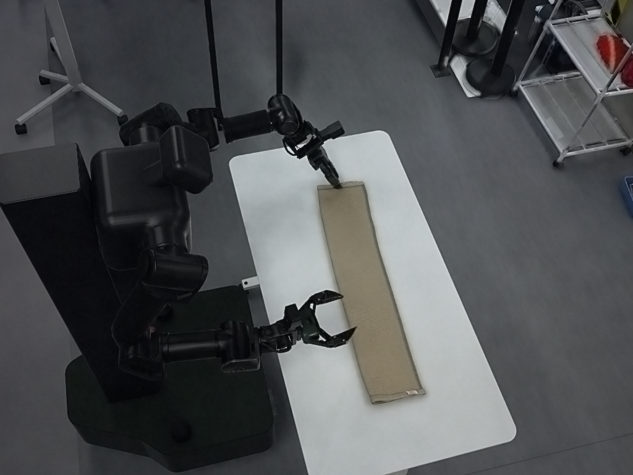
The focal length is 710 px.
What's the distance from my viewpoint to the post @ <483, 86>?
1. 1725cm
2. 390cm
3. 820cm
4. 3628cm
2

How far into the scene is the long brown towel @ <348, 222>, counting from the camera?
1. 843cm
2. 237cm
3. 447cm
2

So how far away from us is pixel <490, 325> in this picture?
1. 91cm
2. 168cm
3. 308cm
4. 566cm
3

What's the length of the vector from the long brown towel @ <348, 222> to the rack @ <575, 122>?
1. 444cm
2. 290cm
3. 123cm
4. 189cm
4

pixel <293, 341> or the rack @ <575, 122> nearer to camera
1. the rack @ <575, 122>
2. pixel <293, 341>
2

In terms of distance to the camera, which is greater: pixel <604, 445> or pixel <263, 57>?
1. pixel <263, 57>
2. pixel <604, 445>
1

Report the depth value at pixel <173, 117>.
1. 132cm
2. 188cm
2

